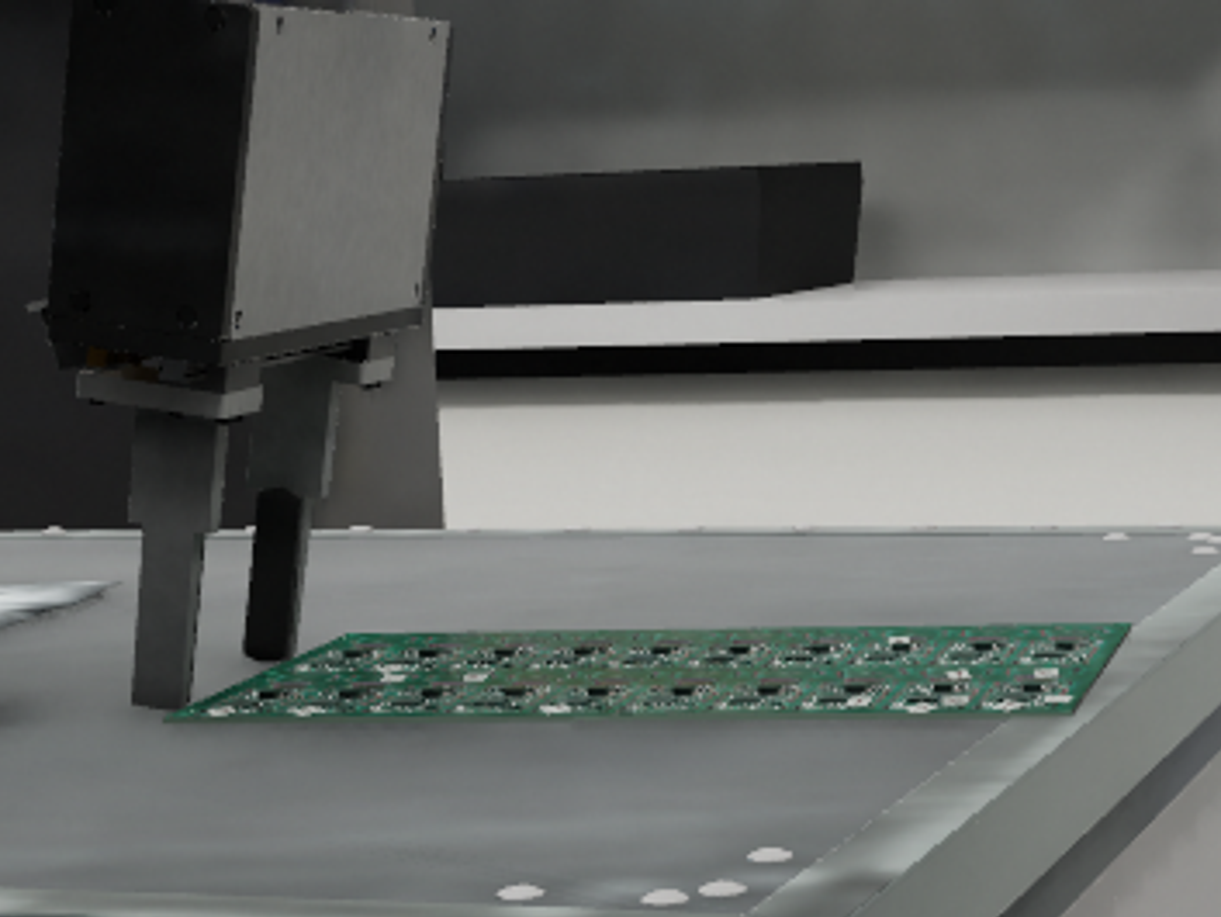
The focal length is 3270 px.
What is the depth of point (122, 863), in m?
0.634
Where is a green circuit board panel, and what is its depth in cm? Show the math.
Position in the image: (676, 673)
Edges: (253, 677), (1103, 670)
Apparent size = sqrt((1103 - 253)**2 + (677 - 670)**2) = 850 px
Actual size ~ 22.0 cm
Depth = focal length * actual size / apparent size = 3270 * 22.0 / 850 = 84.6 cm
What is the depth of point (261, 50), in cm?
75.0
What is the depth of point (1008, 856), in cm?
66.4
